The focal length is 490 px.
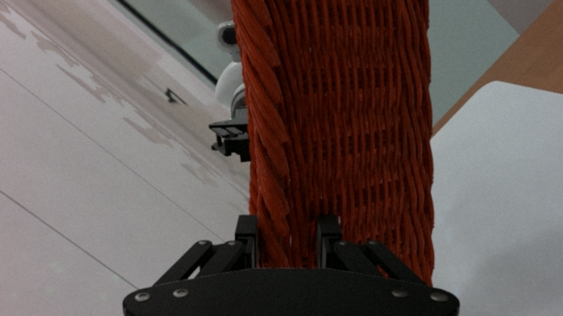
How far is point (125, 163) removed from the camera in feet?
3.376

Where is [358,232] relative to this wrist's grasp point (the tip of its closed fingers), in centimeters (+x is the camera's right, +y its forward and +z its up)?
(3.1, 1.2, -0.1)

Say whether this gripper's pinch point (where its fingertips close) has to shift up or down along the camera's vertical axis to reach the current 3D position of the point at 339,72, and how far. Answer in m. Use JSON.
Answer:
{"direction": "up", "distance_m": 0.065}

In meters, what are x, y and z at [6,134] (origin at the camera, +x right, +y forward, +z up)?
(-0.439, 0.781, 0.037)

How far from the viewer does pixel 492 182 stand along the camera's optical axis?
0.612 metres

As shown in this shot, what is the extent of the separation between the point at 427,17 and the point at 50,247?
59.2 cm

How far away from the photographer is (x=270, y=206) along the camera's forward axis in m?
0.184

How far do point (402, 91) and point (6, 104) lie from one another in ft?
2.789

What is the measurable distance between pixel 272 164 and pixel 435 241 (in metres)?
0.497

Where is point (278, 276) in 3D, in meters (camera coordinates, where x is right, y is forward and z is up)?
(-0.001, 0.144, -0.035)

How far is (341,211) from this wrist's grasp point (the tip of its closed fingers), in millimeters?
25

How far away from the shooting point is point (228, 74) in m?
0.667

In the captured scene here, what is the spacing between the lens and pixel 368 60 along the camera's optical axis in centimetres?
19.6

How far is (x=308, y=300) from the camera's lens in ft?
0.430

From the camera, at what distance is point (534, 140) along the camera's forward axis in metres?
0.601

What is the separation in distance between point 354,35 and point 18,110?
850mm

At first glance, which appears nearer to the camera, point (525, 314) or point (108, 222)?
point (525, 314)

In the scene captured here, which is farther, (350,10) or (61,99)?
(61,99)

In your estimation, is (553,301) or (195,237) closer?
(553,301)

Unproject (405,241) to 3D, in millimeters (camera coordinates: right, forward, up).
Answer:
(56, 223, -38)

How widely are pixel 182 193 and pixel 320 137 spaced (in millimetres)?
970

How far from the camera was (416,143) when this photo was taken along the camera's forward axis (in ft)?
0.699

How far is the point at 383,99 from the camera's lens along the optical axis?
201mm

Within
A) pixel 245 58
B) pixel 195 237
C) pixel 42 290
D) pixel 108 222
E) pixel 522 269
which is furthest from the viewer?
pixel 195 237

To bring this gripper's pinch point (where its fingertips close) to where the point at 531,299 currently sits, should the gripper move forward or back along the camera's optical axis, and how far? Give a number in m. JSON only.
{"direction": "forward", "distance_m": 0.243}

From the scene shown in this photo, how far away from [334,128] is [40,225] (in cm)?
59.0

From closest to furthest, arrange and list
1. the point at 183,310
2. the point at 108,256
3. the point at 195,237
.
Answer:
the point at 183,310 < the point at 108,256 < the point at 195,237
